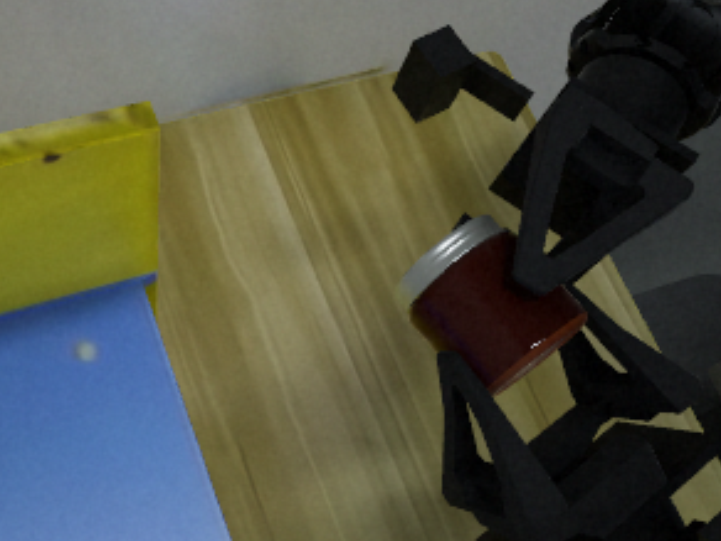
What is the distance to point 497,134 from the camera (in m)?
0.893

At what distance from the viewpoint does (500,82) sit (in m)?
0.490

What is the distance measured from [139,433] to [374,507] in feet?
1.121

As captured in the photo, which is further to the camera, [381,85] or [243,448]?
[381,85]

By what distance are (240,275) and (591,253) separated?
417 millimetres

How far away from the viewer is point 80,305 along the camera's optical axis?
0.438 metres

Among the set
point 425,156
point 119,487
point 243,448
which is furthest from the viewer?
point 425,156

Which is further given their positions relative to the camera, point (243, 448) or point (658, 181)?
point (243, 448)

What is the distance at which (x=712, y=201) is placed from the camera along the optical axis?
6.129 ft

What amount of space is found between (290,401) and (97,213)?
40.1 cm

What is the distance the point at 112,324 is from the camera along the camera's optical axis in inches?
17.23

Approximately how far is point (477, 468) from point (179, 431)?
0.457 feet

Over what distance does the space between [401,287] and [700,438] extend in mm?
153

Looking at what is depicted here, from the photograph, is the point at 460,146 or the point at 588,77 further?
the point at 460,146

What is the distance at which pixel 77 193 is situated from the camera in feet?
1.140

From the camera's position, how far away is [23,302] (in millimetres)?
421

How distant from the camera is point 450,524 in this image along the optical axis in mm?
735

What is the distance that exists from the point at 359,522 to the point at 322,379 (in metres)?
0.114

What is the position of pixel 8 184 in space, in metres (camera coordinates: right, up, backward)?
(-0.124, 0.031, -0.322)

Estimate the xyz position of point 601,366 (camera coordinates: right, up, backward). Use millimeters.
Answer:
(116, -47, -488)

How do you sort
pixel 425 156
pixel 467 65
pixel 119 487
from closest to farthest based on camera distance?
pixel 119 487 < pixel 467 65 < pixel 425 156

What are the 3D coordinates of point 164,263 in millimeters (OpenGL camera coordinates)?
(-162, 6, -771)

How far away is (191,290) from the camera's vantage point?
0.766 m
